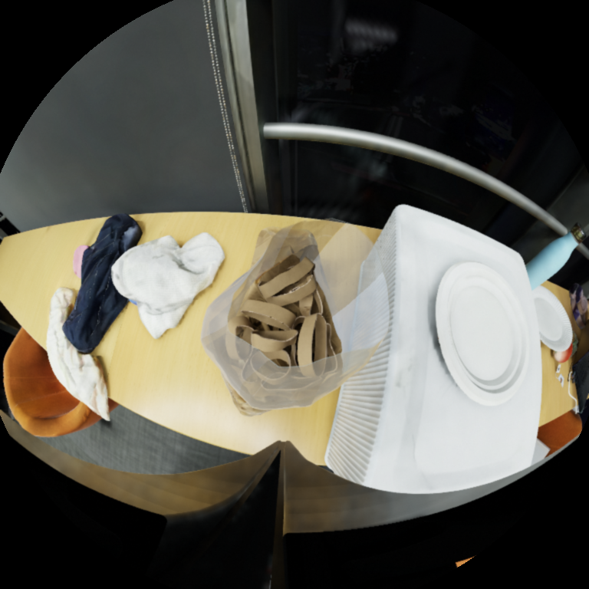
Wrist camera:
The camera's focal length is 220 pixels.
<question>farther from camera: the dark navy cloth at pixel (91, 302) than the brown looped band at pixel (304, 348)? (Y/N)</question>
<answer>Y.</answer>
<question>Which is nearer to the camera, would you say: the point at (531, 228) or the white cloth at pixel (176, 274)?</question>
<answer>The white cloth at pixel (176, 274).</answer>
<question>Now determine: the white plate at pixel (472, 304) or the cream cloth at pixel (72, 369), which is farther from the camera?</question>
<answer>The cream cloth.</answer>
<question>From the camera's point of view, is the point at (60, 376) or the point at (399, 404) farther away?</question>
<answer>The point at (60, 376).</answer>
